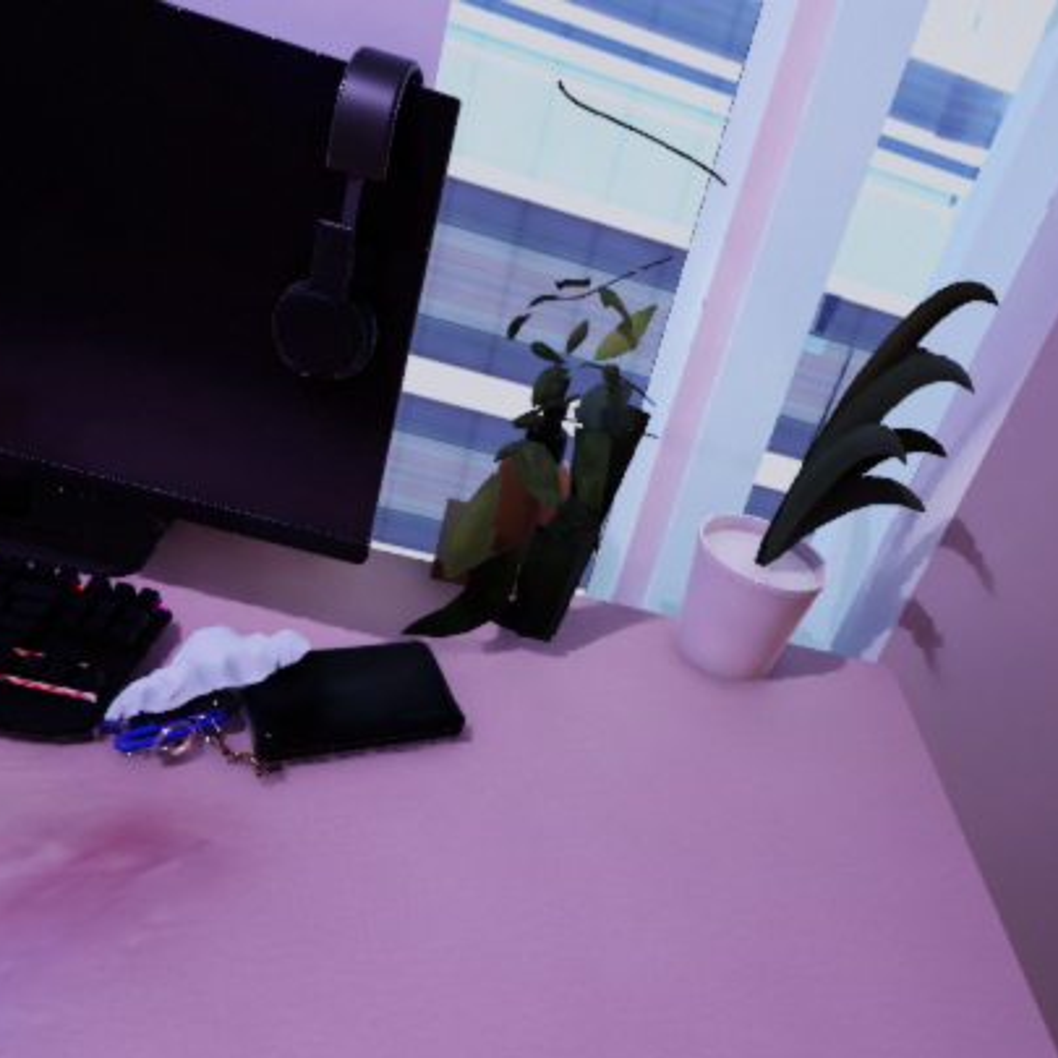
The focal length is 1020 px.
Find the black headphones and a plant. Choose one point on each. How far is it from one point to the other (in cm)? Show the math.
Black headphones: at (317, 343), depth ≈ 71.3 cm
Plant: at (766, 576), depth ≈ 101.7 cm
Gap in the image plane ≈ 38.2 cm
Depth gap = 101.7 - 71.3 = 30.4 cm
Straight-line distance = √(gap in the image plane² + depth gap²) = √(38.2² + 30.4²) = 48.8 cm
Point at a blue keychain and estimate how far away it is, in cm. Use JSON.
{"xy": [173, 717], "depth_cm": 74.6}
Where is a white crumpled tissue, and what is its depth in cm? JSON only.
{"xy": [207, 659], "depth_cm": 76.3}
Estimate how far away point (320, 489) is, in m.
0.81
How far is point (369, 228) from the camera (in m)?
0.73
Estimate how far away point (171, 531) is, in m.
0.96
